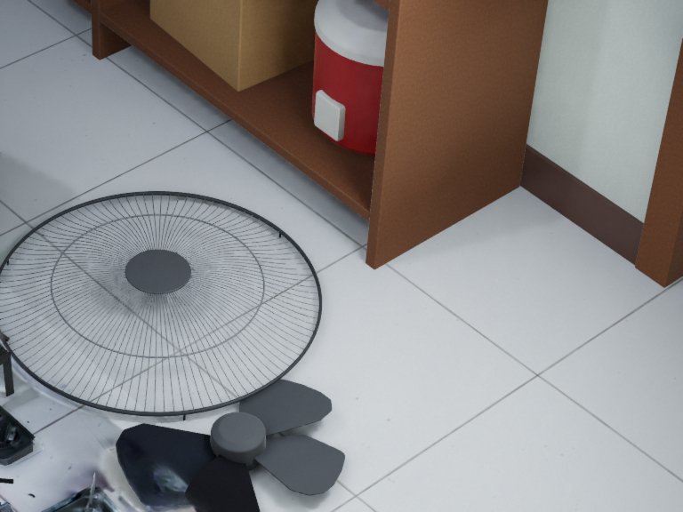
measured depth of the wire fan guard located at column 160, row 268 (m) = 3.39
the spot at column 529, row 271 camera depth (m) = 3.56
the black fan rotor located at column 162, row 476 / the wire fan guard located at column 160, row 268 distance (m) = 0.41
sensor-to-spot at column 362, row 68 distance (m) = 3.45
closest to lens, the black fan rotor located at column 162, row 476 or the spot at column 254, row 156 = black fan rotor located at column 162, row 476
